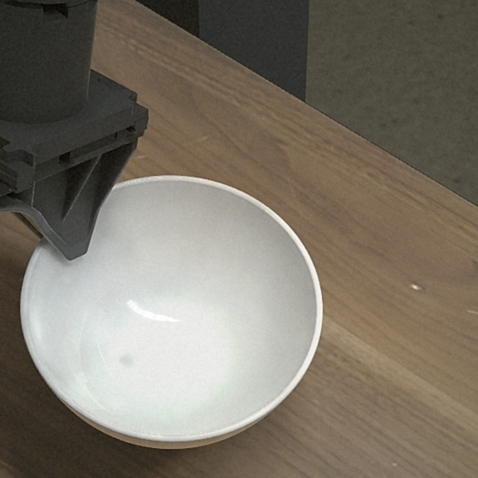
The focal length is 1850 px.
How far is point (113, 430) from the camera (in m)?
0.826
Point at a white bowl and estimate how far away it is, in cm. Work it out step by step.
Location: (167, 353)
Edges: (58, 397), (289, 227)
Size in pixels = sqrt((289 - 58)**2 + (397 - 227)**2) = 287 px
True size ~ 13.7 cm
Distance from the camera = focal length * true size / size in pixels = 1850 * 13.7 / 287 = 88.3 cm
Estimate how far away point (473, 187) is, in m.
2.101
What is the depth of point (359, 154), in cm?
102.3
